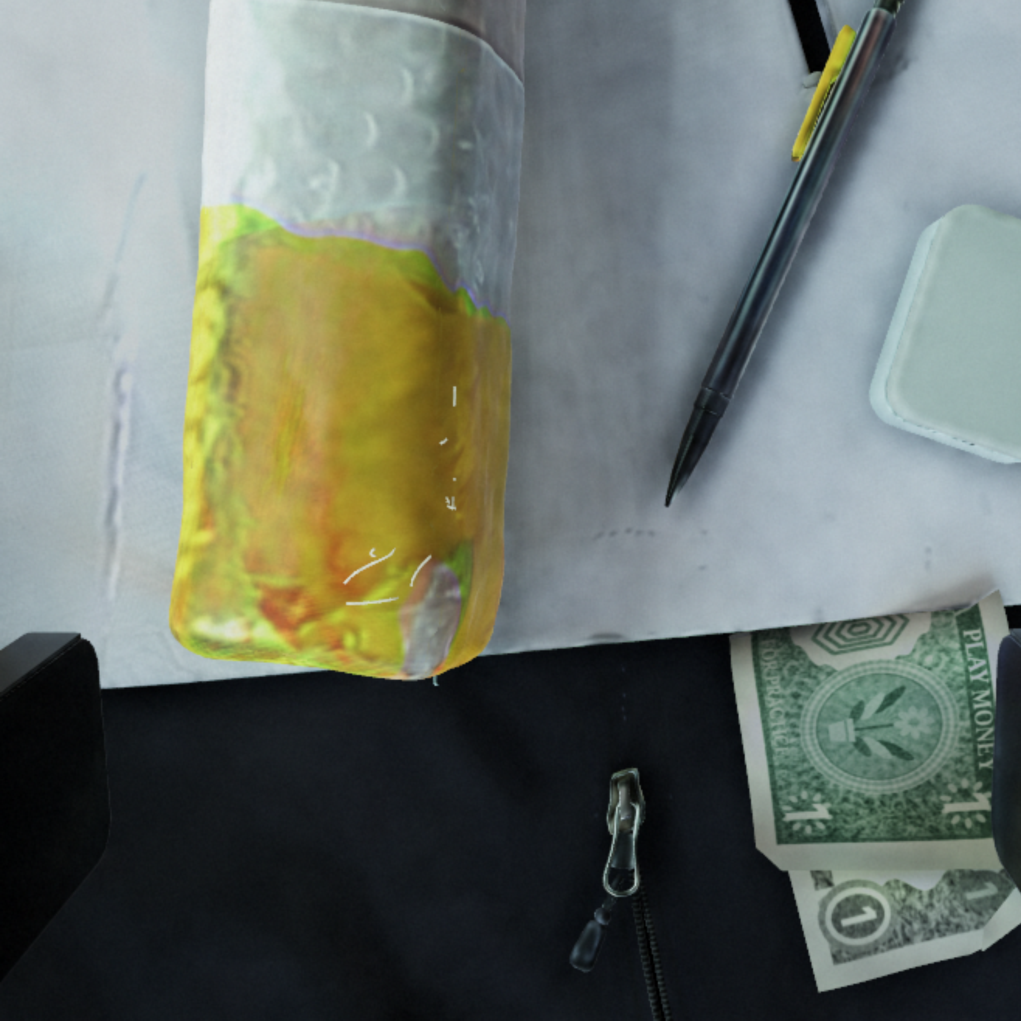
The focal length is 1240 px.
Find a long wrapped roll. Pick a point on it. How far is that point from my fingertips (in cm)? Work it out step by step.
Where the fingertips would meet: pixel (554, 689), depth ≈ 13.0 cm
Long wrapped roll: pixel (390, 67), depth ≈ 23.7 cm
Forward = object depth - fingertip depth = 23.7 - 13.0 = 10.7 cm
Right of the fingertips ≈ -3.5 cm
Down from the fingertips ≈ -9.6 cm
Straight-line distance = √(forward² + right² + down²) = √(10.7² + (-3.5)² + (-9.6)²) = 14.8 cm
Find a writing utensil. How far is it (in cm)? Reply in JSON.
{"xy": [829, 141], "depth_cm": 29.7}
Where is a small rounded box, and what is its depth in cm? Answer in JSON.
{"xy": [969, 366], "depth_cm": 28.3}
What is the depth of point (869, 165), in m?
0.30
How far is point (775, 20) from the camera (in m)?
0.31
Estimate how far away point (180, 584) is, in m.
0.24
